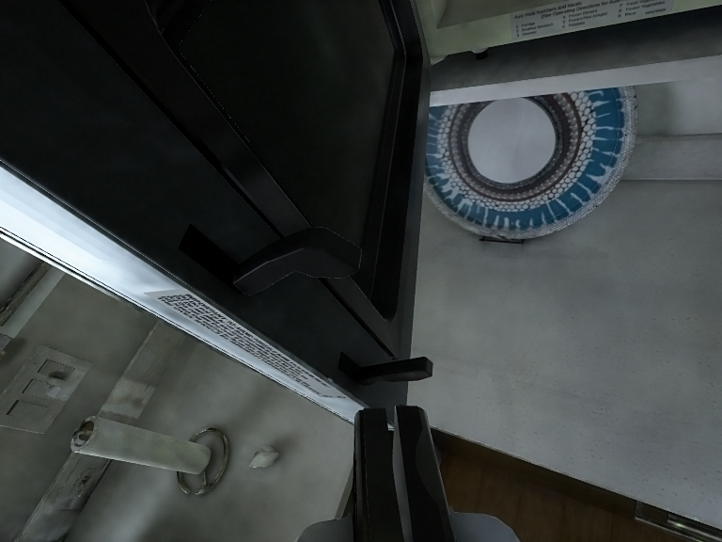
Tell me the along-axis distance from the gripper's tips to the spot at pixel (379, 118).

24.6 centimeters or so.

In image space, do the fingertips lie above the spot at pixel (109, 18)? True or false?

False.

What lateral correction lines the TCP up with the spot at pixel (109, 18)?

Approximately 6.1 centimeters to the left.

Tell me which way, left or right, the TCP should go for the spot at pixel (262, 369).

Left.

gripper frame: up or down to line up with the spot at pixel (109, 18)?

In the gripper's frame, the vertical direction toward the spot at pixel (109, 18) is up.

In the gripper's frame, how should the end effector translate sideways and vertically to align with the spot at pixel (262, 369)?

Go 4.8 centimeters to the left and 1.6 centimeters down.

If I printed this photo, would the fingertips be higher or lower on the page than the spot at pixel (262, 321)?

The fingertips are lower in the photo.

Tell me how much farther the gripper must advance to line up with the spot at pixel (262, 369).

Still 4.8 centimeters.

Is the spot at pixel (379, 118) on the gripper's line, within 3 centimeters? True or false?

False.

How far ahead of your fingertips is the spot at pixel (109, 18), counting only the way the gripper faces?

It's 1.7 centimeters.

